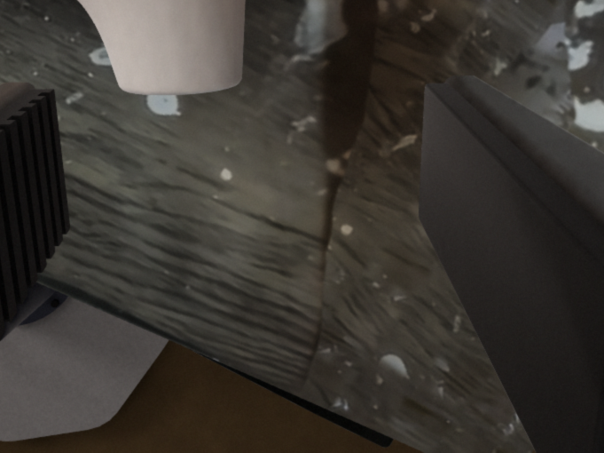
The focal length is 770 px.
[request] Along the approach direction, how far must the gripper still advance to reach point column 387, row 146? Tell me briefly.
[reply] 146mm.
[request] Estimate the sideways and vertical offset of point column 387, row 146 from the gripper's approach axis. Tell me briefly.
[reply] Move the gripper 44mm to the right and 42mm down.
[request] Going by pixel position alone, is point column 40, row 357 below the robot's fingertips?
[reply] Yes.
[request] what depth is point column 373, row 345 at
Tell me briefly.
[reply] Roughly 278mm.
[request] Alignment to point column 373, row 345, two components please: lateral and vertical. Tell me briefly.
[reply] Adjust 40mm to the right and 113mm down.
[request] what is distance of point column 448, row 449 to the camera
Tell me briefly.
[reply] I'd say 284mm.
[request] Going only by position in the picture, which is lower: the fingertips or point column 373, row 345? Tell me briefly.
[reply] In the picture, point column 373, row 345 appears lower than the fingertips.
